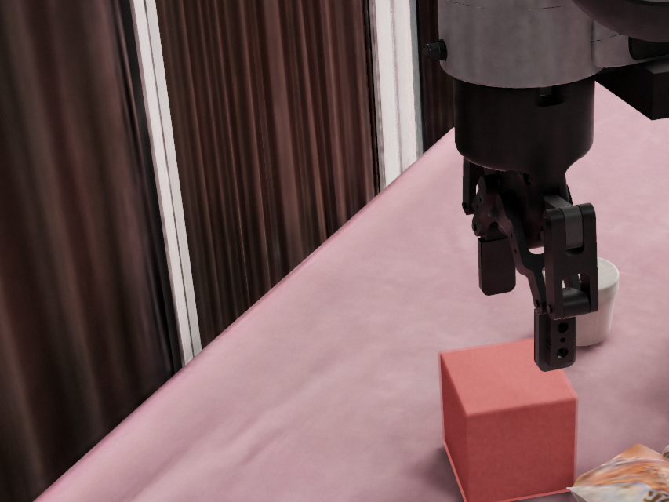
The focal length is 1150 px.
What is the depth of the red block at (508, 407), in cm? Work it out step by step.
Physical size ~ 9.8 cm
Edges: (499, 342), (521, 499)
Apparent size = sqrt((521 - 499)**2 + (499 - 342)**2) = 159 px
Depth = focal length * physical size / apparent size = 1150 * 9.8 / 159 = 70.9 cm
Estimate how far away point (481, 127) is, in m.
0.59
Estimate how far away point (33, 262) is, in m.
0.74
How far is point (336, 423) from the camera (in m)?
0.79
